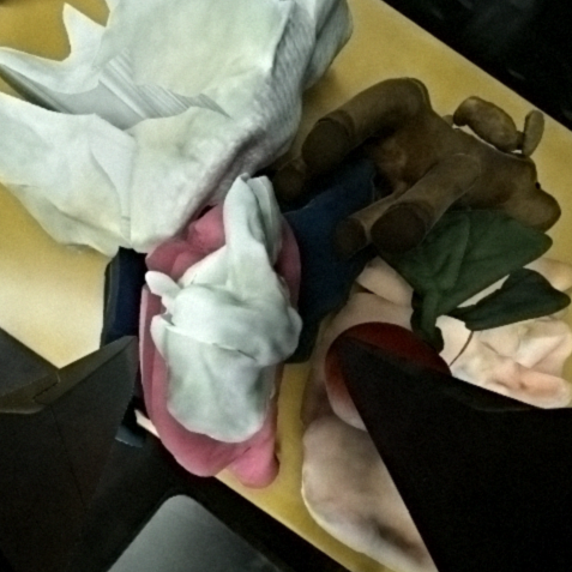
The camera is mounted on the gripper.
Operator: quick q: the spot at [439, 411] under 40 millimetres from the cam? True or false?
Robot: False.
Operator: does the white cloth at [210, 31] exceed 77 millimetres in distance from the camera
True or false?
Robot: True.
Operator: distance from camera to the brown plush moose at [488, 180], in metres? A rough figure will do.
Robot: Maybe 0.26 metres.
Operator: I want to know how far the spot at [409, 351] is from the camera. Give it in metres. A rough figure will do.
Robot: That's 0.19 metres.
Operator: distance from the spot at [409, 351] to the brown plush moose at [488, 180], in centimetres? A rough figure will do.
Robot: Just about 15 centimetres.
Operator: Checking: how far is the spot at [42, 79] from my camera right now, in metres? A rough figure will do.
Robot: Close to 0.18 metres.
